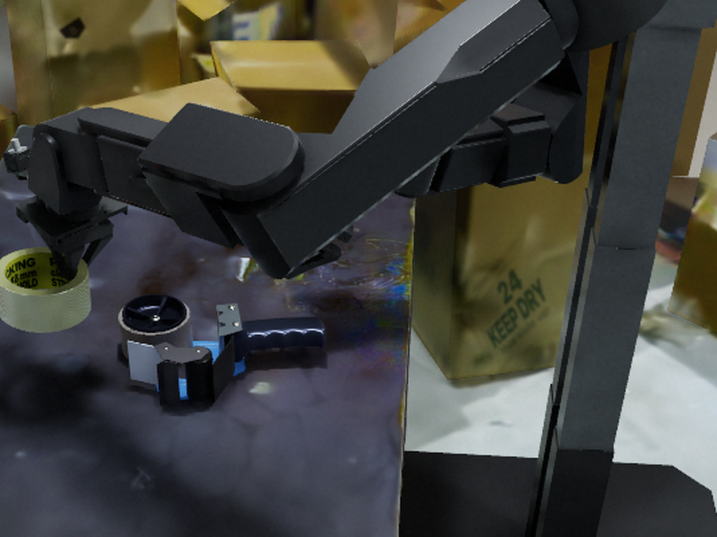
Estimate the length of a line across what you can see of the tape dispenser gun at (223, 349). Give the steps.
Physical span ≈ 20.8 cm
Opposite edges: (145, 382), (305, 316)
Apparent span = √((305 - 145)² + (382 - 316)²) = 173 px
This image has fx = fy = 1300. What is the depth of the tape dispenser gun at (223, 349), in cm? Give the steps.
Depth = focal length · physical span / apparent span = 1300 · 20.8 / 173 = 156.3 cm
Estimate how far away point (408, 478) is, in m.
2.22
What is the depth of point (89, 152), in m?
1.28
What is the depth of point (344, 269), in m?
1.76
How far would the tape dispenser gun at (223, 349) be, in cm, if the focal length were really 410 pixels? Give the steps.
Depth = focal length · physical span / apparent span = 410 · 20.8 / 173 = 49.3 cm
